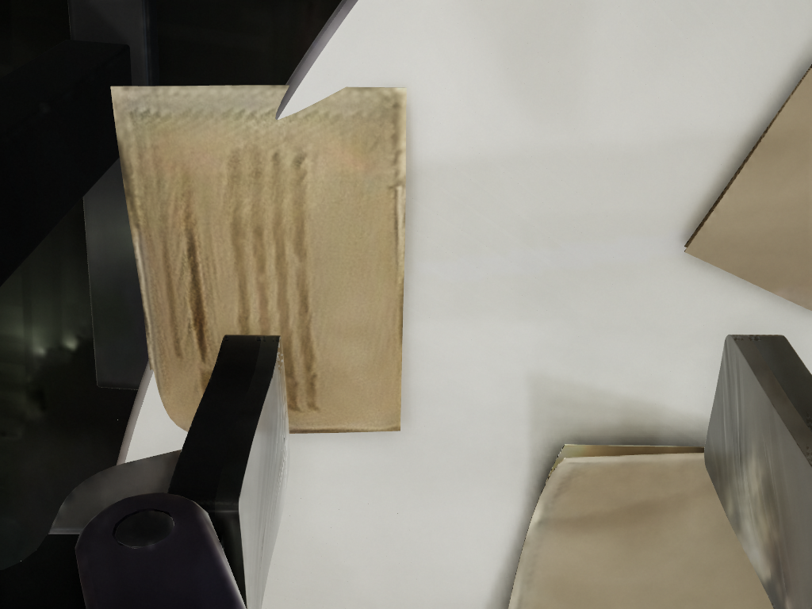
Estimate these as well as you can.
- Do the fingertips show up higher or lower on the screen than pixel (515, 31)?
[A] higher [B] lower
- [B]
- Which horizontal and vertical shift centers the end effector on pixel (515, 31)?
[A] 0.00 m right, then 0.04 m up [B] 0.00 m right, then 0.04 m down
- [A]
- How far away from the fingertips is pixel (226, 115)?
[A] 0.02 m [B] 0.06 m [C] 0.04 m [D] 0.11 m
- [B]
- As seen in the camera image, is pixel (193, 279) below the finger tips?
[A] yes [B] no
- [B]
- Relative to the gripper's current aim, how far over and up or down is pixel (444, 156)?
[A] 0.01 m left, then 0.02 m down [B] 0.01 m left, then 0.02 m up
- [B]
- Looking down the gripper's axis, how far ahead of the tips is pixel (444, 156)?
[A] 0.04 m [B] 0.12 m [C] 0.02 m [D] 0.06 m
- [A]
